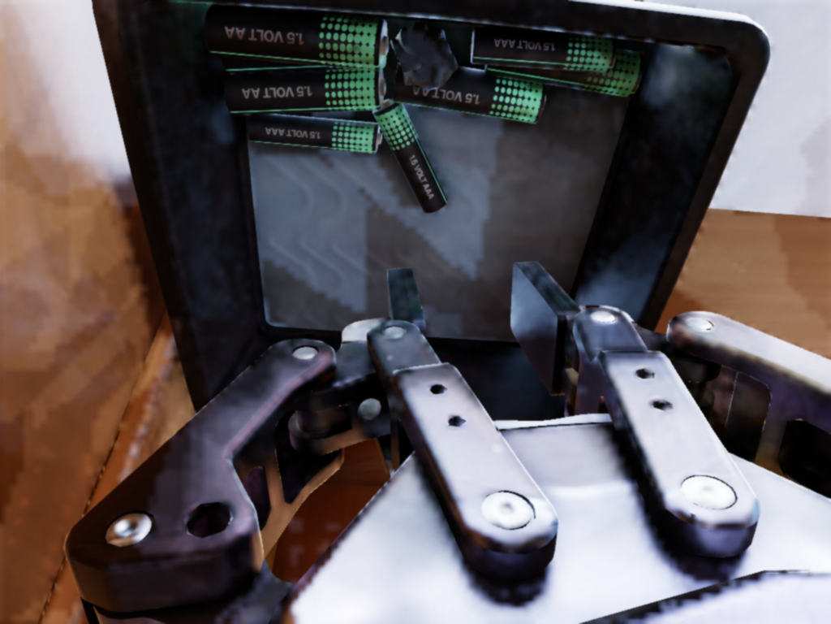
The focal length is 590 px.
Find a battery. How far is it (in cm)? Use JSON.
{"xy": [403, 129], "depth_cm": 20.4}
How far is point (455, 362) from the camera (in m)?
0.274
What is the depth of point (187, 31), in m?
0.173
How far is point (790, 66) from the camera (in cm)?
19.9
